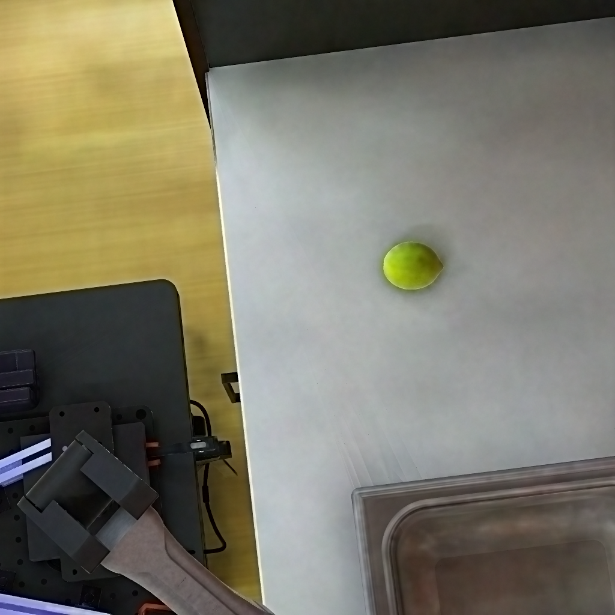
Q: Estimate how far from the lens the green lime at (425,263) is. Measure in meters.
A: 1.87
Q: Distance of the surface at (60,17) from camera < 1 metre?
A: No
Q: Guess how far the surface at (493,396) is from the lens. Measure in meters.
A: 1.88
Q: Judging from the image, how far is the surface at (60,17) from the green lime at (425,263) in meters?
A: 1.31
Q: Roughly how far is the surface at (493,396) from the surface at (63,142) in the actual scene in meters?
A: 1.25
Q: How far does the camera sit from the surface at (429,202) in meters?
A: 1.94
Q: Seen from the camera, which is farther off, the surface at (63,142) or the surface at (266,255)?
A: surface at (63,142)
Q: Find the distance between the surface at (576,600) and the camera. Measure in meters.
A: 1.93
